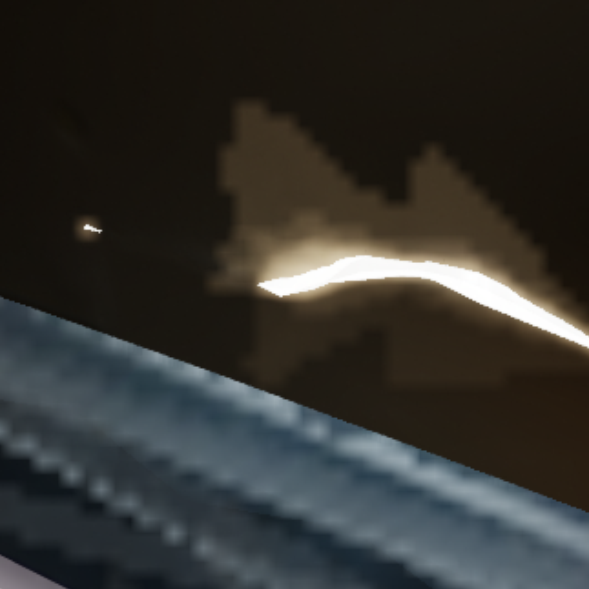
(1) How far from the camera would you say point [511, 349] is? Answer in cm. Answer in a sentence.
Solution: The estimated depth of point [511, 349] from the camera is 16.3 cm.
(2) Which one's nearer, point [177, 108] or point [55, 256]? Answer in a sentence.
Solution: Comparing point [177, 108] with point [55, 256], the nearer to the camera is point [177, 108].
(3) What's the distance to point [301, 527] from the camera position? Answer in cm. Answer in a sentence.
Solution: From the look of it, point [301, 527] is 19.3 cm from the camera.
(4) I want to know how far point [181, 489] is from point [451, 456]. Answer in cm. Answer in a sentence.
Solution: The distance of point [181, 489] from point [451, 456] is about 5.8 cm.
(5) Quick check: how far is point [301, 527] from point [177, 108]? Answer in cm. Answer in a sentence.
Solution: Going straight from point [301, 527] to point [177, 108] covers 9.1 cm.
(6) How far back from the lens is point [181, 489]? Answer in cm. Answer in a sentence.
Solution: Point [181, 489] lies at roughly 19.9 cm from the camera.
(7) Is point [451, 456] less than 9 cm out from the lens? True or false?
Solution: false
